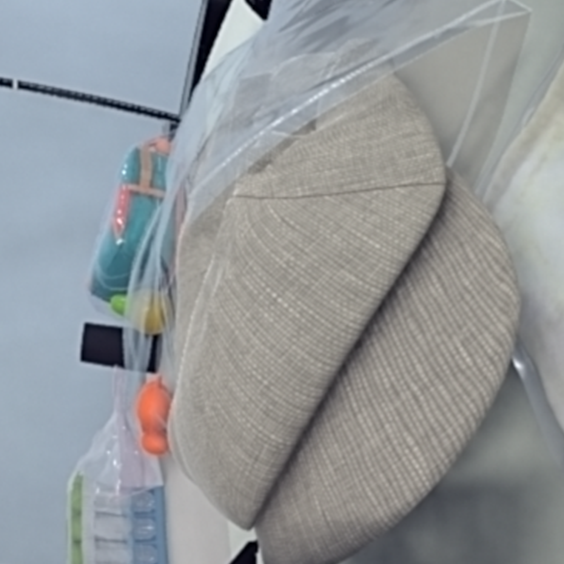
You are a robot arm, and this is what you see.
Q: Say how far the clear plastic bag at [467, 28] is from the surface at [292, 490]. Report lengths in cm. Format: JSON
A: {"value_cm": 11.6}
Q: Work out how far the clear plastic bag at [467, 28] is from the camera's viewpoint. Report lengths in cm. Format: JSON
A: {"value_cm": 8.0}
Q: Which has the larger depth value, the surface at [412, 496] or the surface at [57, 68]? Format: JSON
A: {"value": "surface at [57, 68]"}
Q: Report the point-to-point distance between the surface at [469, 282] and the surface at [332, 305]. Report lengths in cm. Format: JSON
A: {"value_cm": 2.9}
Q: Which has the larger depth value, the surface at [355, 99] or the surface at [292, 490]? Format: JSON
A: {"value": "surface at [355, 99]"}
